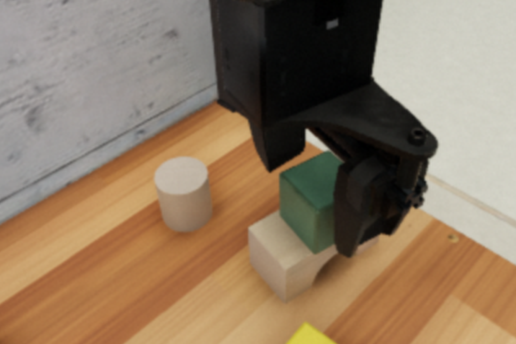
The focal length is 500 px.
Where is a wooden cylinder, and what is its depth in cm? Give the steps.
Position in the image: (175, 199)
Edges: (176, 158), (193, 231)
Apparent span = √((193 − 176)² + (231 − 158)²) = 75 px
Real span ≈ 4.0 cm
Depth = focal length × real span / apparent span = 500 × 4.0 / 75 = 26.7 cm
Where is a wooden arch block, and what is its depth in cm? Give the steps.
Position in the image: (275, 242)
Edges: (262, 220), (313, 279)
Apparent span = √((313 − 262)² + (279 − 220)²) = 78 px
Real span ≈ 3.6 cm
Depth = focal length × real span / apparent span = 500 × 3.6 / 78 = 23.1 cm
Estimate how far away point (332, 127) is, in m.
0.158
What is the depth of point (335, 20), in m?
0.146
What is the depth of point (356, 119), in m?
0.158
